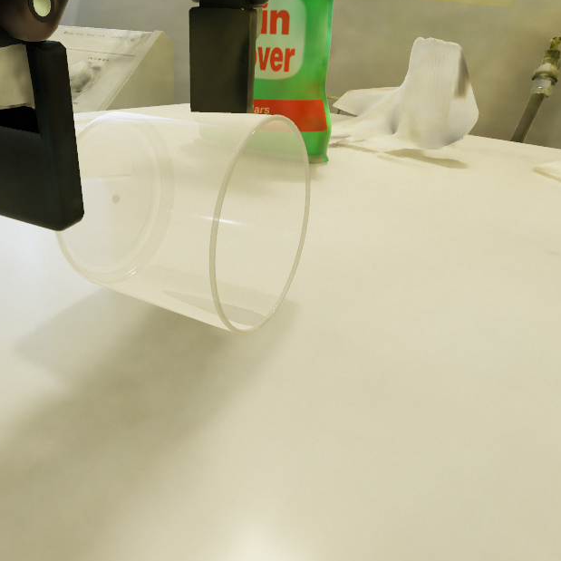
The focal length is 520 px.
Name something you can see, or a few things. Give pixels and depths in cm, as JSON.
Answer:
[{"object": "clear measuring cap", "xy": [196, 196], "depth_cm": 13.0}, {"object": "crumpled white paper", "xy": [428, 99], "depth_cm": 43.7}]

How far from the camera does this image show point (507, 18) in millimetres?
729

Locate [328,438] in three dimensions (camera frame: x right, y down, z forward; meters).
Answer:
(0.010, 0.037, 0.128)

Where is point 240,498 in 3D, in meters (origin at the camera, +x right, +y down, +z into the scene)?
(-0.009, 0.044, 0.109)

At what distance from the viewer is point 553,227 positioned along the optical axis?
296mm

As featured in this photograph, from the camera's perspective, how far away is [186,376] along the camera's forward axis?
14.2cm

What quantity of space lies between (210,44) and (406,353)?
11.7 centimetres

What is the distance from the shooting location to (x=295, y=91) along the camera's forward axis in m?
0.369

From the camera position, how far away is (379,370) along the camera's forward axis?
0.156 metres

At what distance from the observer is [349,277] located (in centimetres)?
21.1

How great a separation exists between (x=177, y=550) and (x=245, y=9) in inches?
5.83

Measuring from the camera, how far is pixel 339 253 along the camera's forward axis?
23.3cm

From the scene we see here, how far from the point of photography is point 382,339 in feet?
0.562

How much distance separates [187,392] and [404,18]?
0.812 meters
